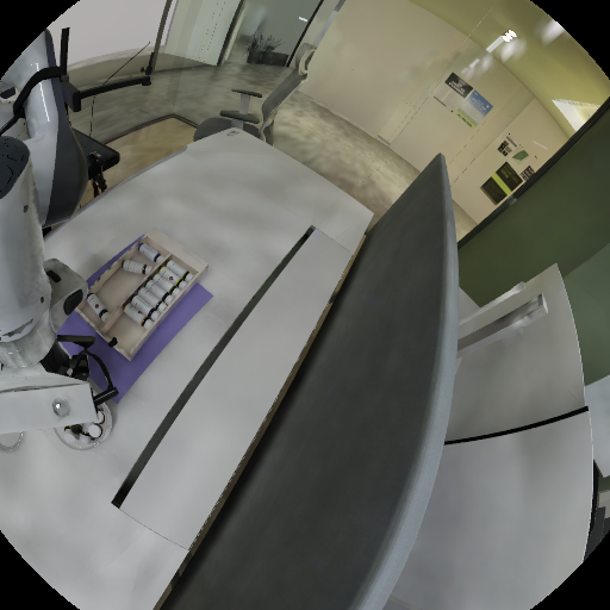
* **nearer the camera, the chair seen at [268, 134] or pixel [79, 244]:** Pixel [79, 244]
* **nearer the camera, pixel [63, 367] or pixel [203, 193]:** Pixel [63, 367]
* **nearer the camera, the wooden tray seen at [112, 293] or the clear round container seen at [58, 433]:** The clear round container
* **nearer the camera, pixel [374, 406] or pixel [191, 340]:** Pixel [374, 406]
